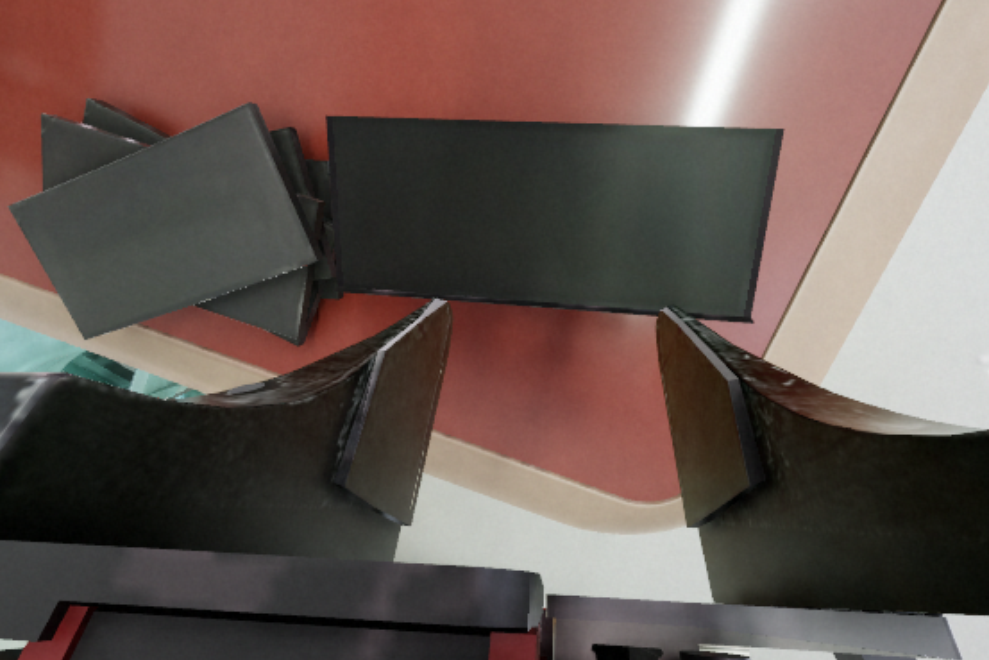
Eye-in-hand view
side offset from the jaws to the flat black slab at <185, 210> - left: 20.5 cm
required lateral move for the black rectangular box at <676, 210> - right
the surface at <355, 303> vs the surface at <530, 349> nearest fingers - the surface at <530, 349>
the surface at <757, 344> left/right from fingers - right: 13.0 cm
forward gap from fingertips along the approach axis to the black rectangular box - 4.6 cm
